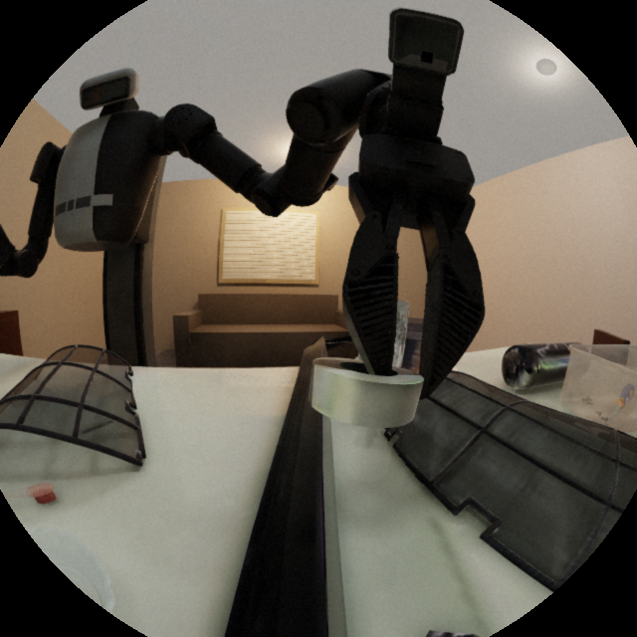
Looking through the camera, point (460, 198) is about 13.5 centimeters away.
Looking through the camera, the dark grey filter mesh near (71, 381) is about 17.1 centimeters away.
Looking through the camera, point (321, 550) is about 6.3 centimeters away.
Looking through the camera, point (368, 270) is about 11.9 centimeters away.
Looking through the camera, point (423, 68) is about 9.4 centimeters away.
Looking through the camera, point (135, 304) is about 57.8 centimeters away.
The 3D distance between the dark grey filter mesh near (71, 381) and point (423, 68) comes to 42.3 centimeters.
